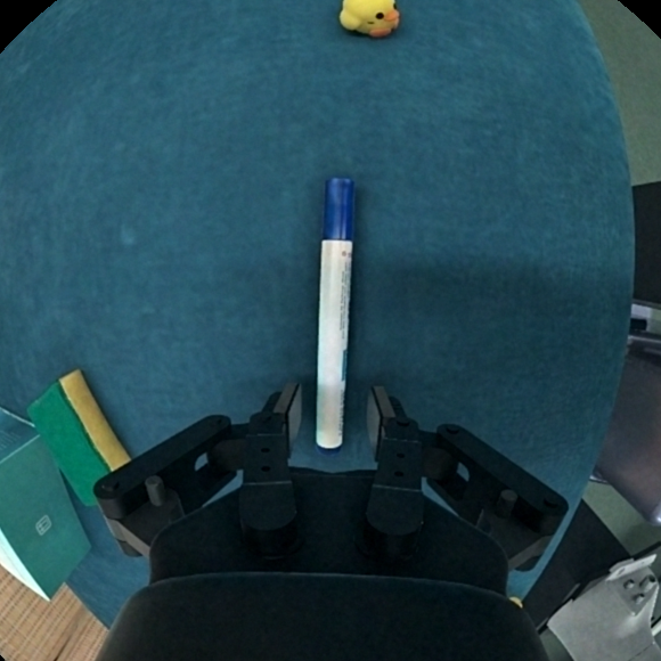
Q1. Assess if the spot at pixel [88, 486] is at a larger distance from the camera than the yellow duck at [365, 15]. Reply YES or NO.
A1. YES

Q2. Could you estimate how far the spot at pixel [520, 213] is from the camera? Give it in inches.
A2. 5.7 in.

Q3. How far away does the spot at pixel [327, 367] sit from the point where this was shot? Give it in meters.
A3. Somewhere near 0.150 m.

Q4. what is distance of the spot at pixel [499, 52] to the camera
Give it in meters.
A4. That's 0.123 m.

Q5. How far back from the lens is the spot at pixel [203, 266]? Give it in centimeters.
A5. Roughly 15.7 cm from the viewpoint.

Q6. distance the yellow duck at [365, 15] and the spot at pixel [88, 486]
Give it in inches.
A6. Just about 13.9 in.

